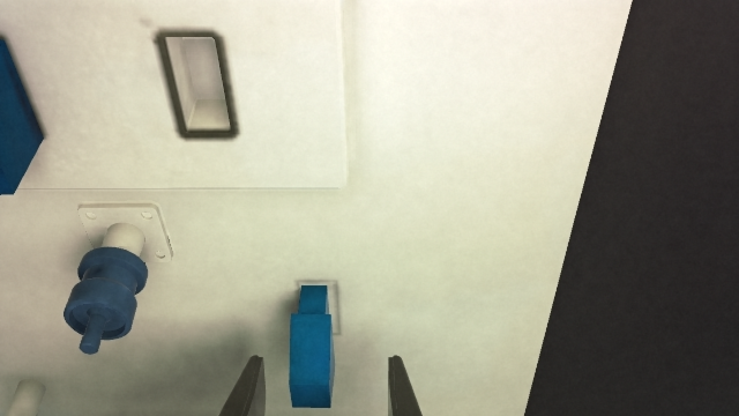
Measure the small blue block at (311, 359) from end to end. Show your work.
True span ≈ 2.9 cm
Edges: (311, 285), (311, 407)
Span in pixels = 407 − 285 = 122 px
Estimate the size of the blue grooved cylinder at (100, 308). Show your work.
True span ≈ 2.3 cm
Edges: (86, 353), (120, 248)
Span in pixels = √((120 − 86)² + (353 − 248)²) = 110 px
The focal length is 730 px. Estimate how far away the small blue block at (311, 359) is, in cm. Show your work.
Distance from the camera = focal length × true span ÷ span in pixels = 730 × 2.9 ÷ 122 = 17.4 cm
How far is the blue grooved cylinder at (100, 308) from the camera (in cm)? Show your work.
Distance from the camera = focal length × true span ÷ span in pixels = 730 × 2.3 ÷ 110 = 15.3 cm
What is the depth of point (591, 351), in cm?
20.9
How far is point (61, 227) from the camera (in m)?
0.165
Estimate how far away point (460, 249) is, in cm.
17.0
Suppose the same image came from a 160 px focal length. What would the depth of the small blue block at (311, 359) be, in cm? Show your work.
Distance from the camera = focal length × true span ÷ span in pixels = 160 × 2.9 ÷ 122 = 3.8 cm
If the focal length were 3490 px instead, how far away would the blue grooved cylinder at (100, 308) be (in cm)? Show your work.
Distance from the camera = focal length × true span ÷ span in pixels = 3490 × 2.3 ÷ 110 = 73.0 cm
